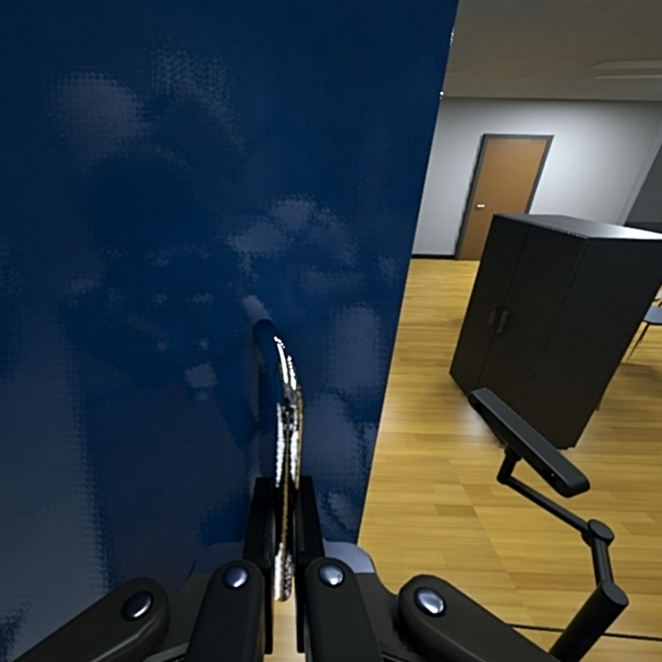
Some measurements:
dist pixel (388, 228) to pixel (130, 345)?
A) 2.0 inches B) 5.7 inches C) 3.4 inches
C
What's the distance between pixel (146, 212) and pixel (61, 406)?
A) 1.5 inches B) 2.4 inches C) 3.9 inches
B
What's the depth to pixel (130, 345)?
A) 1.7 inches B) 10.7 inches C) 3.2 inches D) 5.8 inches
C
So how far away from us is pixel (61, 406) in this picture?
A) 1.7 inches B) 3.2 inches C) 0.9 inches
B
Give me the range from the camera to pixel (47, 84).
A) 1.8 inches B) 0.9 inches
A
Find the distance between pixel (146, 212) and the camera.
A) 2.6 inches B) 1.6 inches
A
